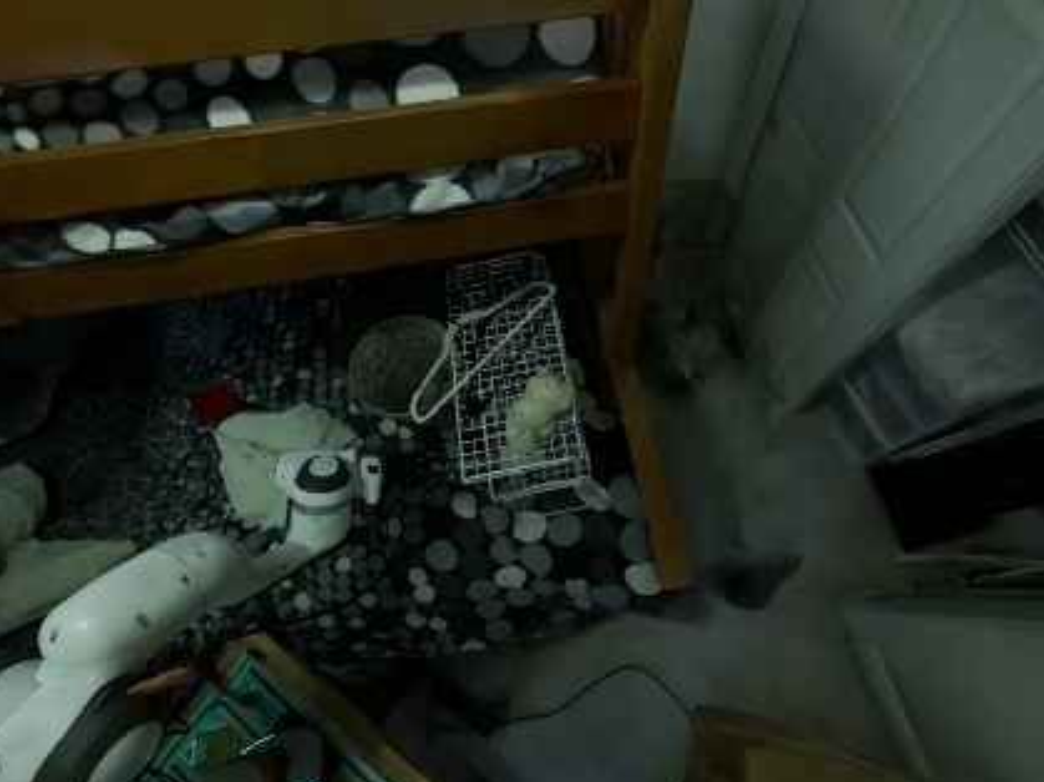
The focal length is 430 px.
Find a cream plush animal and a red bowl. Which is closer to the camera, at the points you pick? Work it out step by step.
Cream plush animal: pixel (524, 437), depth ≈ 83.5 cm
Red bowl: pixel (208, 409), depth ≈ 132.5 cm
Comparison: 83.5 < 132.5
Closer: cream plush animal
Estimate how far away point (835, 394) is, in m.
2.12
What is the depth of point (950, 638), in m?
1.22
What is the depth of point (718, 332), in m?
2.33
